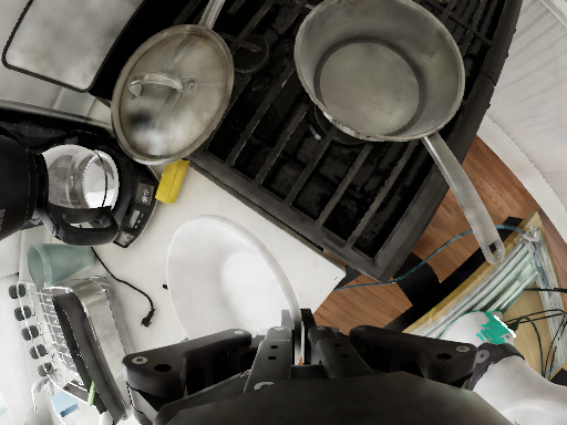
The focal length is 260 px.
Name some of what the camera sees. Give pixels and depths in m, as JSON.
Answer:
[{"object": "dish rack", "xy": [110, 317], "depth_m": 0.400}, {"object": "stove grate", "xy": [239, 182], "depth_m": 0.359}, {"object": "covered steel pot", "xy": [209, 11], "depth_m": 0.259}, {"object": "pot lid", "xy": [168, 82], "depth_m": 0.246}, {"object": "yellow block", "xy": [163, 193], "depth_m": 0.394}, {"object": "long dark grey container", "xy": [107, 400], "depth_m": 0.328}]

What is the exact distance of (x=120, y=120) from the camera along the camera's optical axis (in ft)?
0.999

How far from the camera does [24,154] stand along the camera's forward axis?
20.6 centimetres

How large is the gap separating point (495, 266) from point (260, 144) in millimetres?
508

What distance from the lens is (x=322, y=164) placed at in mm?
405

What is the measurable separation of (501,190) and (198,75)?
1.601 m

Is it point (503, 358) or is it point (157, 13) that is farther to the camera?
point (157, 13)

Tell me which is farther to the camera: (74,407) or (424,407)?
(74,407)

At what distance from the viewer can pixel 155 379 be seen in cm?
6.1

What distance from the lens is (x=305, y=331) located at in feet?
0.389

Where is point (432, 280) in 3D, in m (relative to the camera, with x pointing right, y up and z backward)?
(0.378, -0.173, -0.572)

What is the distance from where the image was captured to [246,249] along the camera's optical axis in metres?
0.199

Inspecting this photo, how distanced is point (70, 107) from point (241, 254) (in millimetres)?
543

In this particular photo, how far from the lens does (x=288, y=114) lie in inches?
16.00

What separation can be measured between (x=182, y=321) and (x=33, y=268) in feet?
1.464

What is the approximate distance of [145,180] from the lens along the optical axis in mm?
390

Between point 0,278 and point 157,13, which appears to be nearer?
point 157,13

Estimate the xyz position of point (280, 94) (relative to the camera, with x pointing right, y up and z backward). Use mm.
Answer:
(-5, 197, -405)
